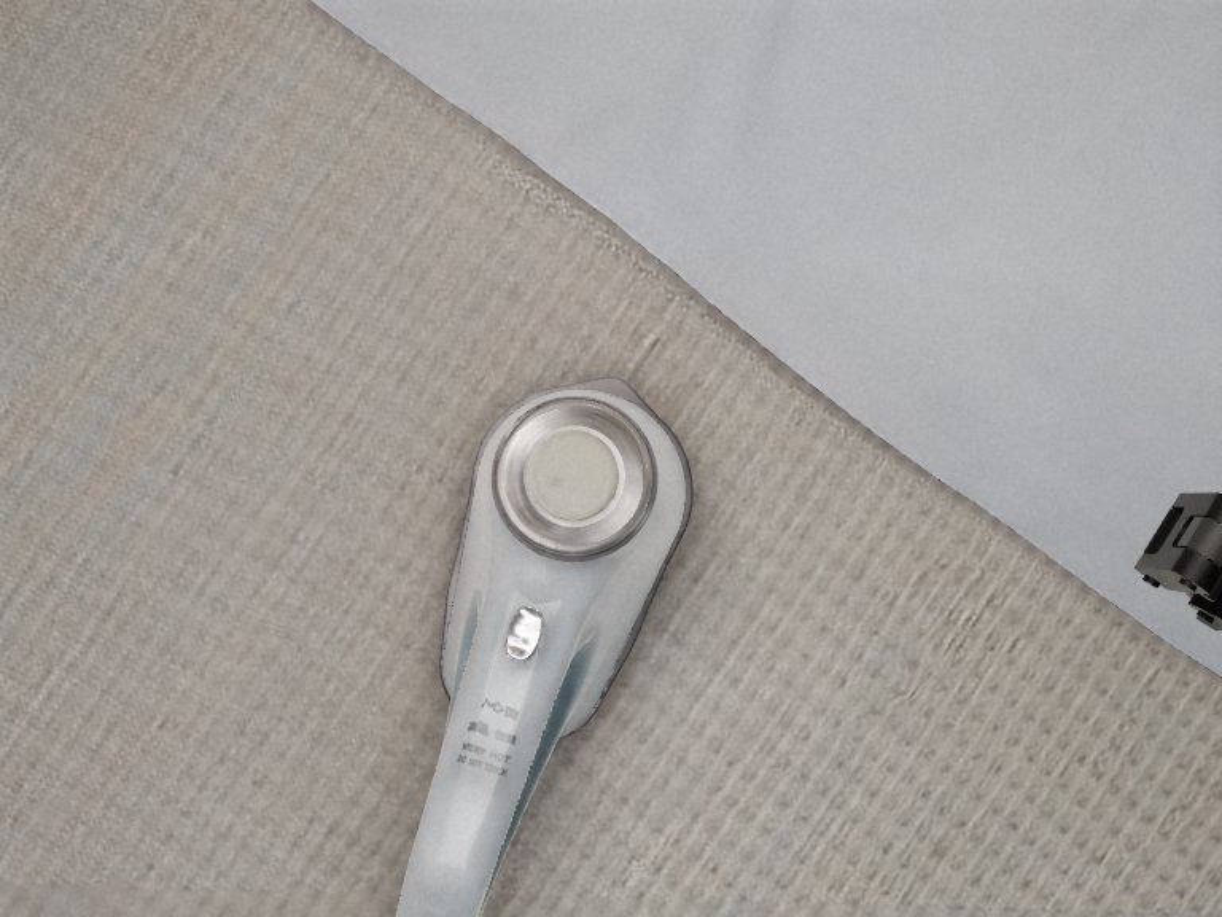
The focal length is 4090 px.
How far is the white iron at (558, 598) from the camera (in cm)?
146.3
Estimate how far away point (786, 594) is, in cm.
147.1
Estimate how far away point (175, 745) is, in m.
1.47
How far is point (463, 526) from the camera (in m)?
1.47
